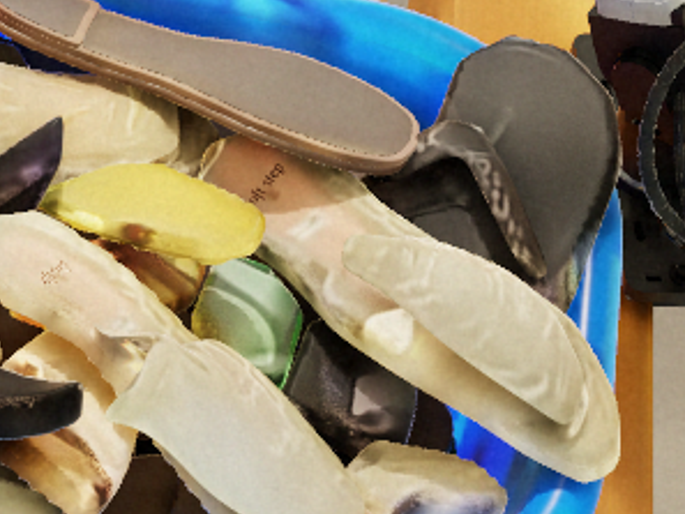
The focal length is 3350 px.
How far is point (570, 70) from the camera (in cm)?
178.4
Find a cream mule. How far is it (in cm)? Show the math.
Location: (510, 356)
Opposite edges: (201, 164), (620, 428)
Span in pixels = sqrt((620 - 201)^2 + (428 - 164)^2) = 495 px
True span ≈ 26.0 cm
Depth = focal length * true span / span in pixels = 3350 * 26.0 / 495 = 176.0 cm
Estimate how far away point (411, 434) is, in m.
1.709
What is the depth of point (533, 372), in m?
1.633
